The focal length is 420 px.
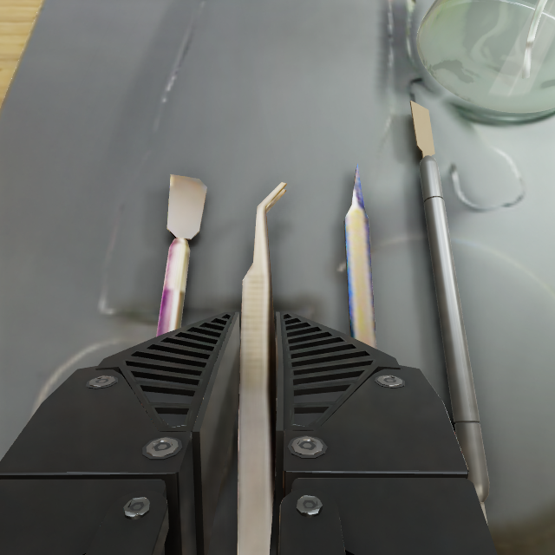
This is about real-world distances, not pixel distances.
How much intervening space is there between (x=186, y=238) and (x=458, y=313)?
0.101 metres

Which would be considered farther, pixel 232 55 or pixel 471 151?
pixel 232 55

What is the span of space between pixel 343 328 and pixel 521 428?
6.5cm

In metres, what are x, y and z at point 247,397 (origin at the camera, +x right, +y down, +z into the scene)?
(-0.009, 0.036, 0.126)

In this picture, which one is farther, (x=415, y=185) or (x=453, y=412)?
(x=415, y=185)

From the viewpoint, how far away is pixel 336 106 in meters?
0.193

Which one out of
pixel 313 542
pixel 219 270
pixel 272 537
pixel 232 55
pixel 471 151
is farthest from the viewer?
pixel 232 55

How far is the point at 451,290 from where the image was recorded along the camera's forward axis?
147mm

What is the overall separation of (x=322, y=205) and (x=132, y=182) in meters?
0.080

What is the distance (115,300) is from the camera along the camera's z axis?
0.508 feet

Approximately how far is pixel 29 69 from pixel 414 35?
0.191m

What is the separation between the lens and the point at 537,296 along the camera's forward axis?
0.156m

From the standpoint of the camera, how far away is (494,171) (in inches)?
7.03

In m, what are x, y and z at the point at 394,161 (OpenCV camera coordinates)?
(0.050, -0.050, 0.181)

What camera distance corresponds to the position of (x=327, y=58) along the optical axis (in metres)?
0.206

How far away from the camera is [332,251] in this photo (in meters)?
0.163

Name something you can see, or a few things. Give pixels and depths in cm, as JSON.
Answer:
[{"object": "beige tweezers", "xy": [251, 388], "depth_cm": 12.7}, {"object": "grey metal paste scraper", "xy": [460, 361], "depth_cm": 13.7}, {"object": "purple handled paste scraper", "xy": [192, 199], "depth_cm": 16.7}]

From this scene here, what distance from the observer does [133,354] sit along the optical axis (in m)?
0.094
